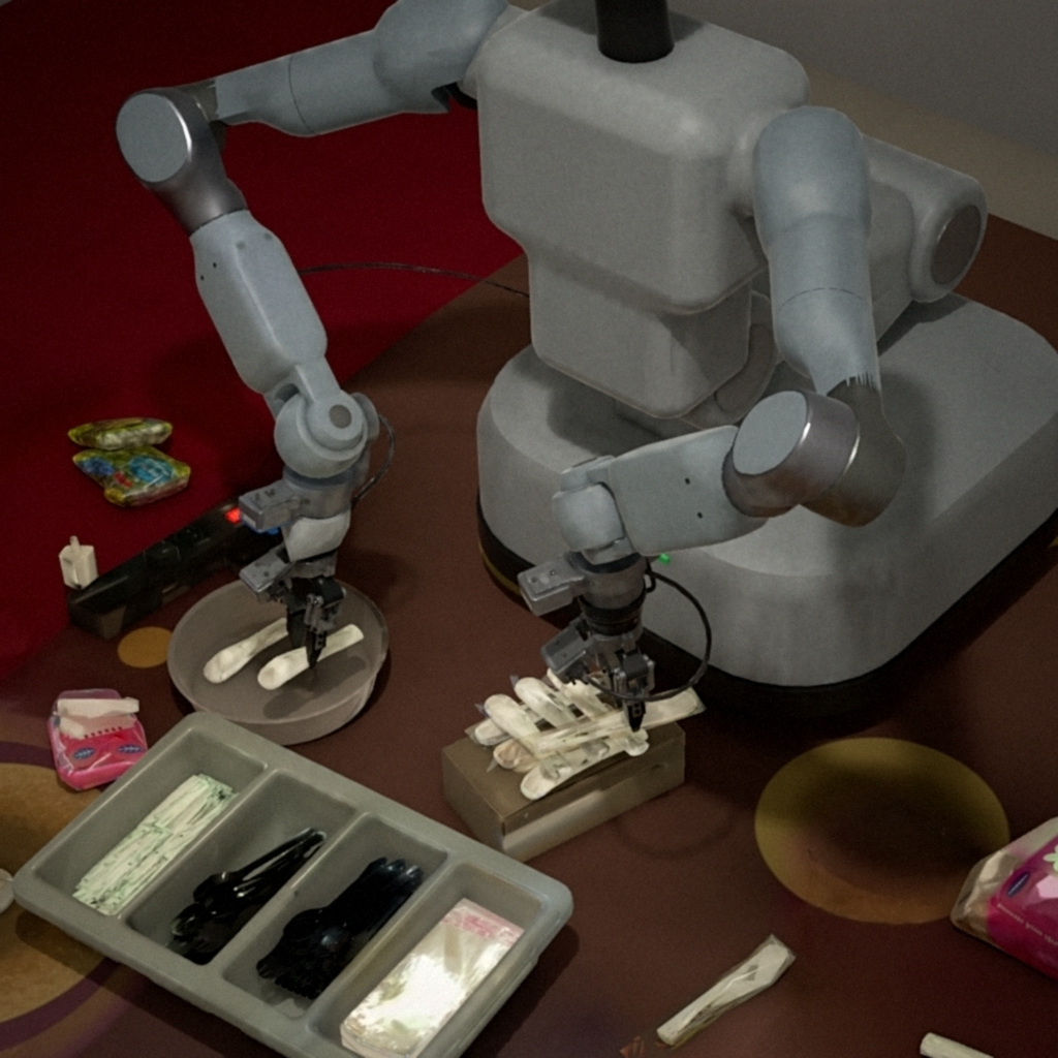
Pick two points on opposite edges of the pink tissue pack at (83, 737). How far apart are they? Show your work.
Physical size ≈ 10.2 cm
Endpoints: (51, 744), (141, 727)
Size in the image = sqrt((141 - 51)^2 + (744 - 727)^2) = 92 px
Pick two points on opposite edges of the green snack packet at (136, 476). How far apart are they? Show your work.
Physical size ≈ 12.5 cm
Endpoints: (94, 480), (190, 472)
Size in the image = sqrt((190 - 94)^2 + (480 - 472)^2) = 96 px
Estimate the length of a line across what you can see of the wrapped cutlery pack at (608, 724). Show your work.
Physical size ≈ 22.5 cm
Endpoints: (499, 758), (698, 698)
Size in the image = sqrt((698 - 499)^2 + (758 - 698)^2) = 208 px
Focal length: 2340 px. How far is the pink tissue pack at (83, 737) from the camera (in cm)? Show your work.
Depth = focal length * physical size / size in the image = 2340 * 10.2 / 92 = 259.4 cm
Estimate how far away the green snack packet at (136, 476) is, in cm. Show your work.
Depth = focal length * physical size / size in the image = 2340 * 12.5 / 96 = 304.7 cm
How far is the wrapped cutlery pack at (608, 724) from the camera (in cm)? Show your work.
Depth = focal length * physical size / size in the image = 2340 * 22.5 / 208 = 253.1 cm
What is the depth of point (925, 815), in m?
2.548
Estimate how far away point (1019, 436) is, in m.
2.648
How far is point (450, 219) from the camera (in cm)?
348.0
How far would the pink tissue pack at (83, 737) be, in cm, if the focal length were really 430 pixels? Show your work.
Depth = focal length * physical size / size in the image = 430 * 10.2 / 92 = 47.7 cm
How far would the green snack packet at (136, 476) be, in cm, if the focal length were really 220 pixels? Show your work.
Depth = focal length * physical size / size in the image = 220 * 12.5 / 96 = 28.6 cm
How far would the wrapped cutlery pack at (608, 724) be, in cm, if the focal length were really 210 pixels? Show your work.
Depth = focal length * physical size / size in the image = 210 * 22.5 / 208 = 22.7 cm
